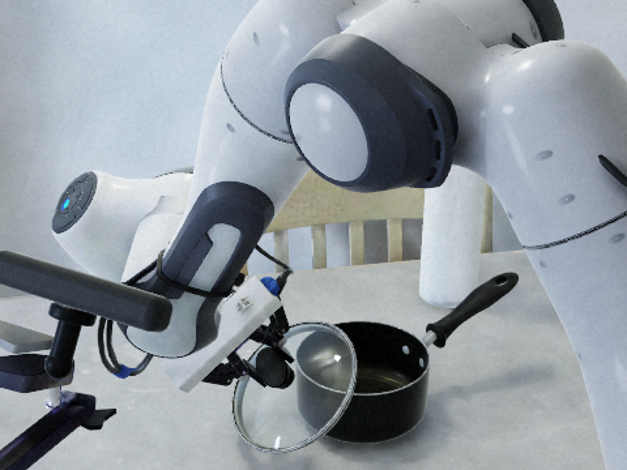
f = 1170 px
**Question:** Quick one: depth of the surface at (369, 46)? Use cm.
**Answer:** About 72.6 cm

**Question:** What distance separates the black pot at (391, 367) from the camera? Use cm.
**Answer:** About 151.2 cm

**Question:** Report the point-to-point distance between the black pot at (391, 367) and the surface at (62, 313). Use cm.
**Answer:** About 63.3 cm

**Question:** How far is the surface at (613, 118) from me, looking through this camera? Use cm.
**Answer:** About 69.5 cm

